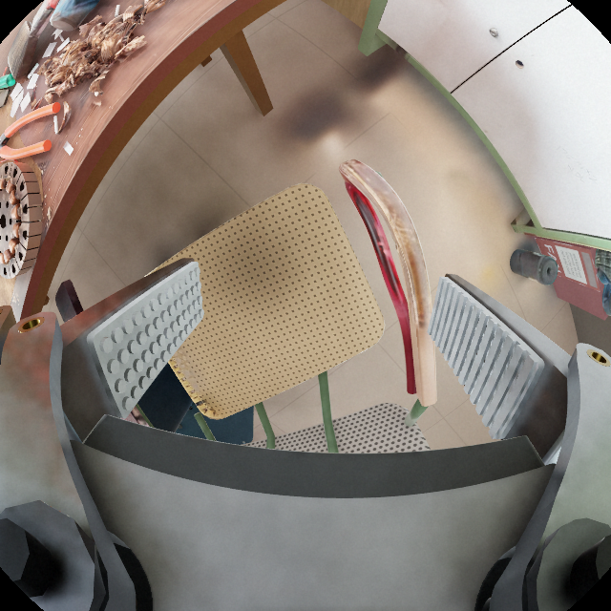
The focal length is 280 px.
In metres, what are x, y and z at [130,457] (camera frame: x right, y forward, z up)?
(-0.017, 0.020, -0.015)

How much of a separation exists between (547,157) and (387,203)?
2.109 feet

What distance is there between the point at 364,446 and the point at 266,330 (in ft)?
0.92

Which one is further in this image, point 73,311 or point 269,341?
point 269,341

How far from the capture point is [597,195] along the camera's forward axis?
36.3 cm

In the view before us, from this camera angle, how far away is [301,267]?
0.48m

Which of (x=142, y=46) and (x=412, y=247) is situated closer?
(x=142, y=46)

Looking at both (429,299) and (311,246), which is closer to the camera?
(429,299)

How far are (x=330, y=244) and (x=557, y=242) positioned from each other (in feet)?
3.24

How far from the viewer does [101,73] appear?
0.13 metres

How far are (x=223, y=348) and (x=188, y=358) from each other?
88 millimetres

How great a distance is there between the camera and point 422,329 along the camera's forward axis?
0.29 metres

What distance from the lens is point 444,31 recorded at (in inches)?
14.56

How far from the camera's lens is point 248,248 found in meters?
0.47

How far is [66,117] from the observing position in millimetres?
143

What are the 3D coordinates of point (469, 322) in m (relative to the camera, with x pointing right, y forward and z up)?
(0.045, 0.066, -0.005)

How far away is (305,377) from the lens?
546 mm
